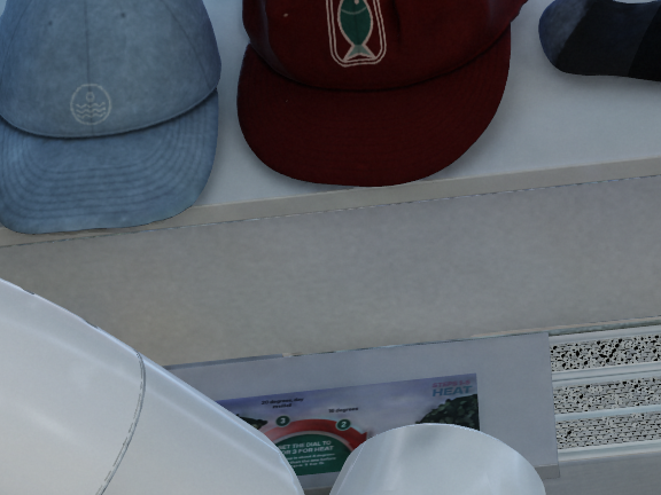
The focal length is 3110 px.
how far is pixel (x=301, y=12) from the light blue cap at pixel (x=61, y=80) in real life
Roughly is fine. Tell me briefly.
Approximately 17cm.
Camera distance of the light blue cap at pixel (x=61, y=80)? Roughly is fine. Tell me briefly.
About 208cm from the camera.
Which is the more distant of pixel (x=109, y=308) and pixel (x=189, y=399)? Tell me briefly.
It would be pixel (x=109, y=308).
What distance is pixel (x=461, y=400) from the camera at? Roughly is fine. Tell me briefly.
Roughly 215cm.
